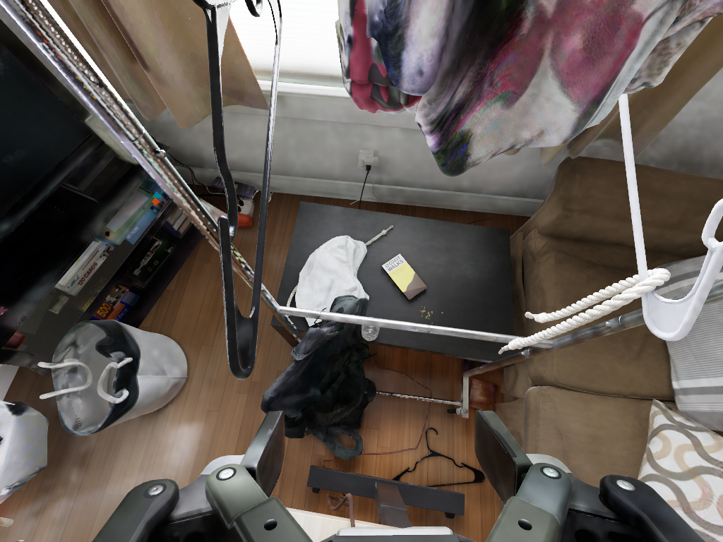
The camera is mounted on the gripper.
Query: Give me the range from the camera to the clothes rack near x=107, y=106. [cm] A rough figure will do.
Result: Approximately 27 cm.
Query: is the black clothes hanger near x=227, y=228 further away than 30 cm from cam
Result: No.
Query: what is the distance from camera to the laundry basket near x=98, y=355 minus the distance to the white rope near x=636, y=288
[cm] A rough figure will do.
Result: Approximately 116 cm.
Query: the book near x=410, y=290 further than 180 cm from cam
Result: No.
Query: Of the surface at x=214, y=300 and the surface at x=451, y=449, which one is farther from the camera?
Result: The surface at x=214, y=300.
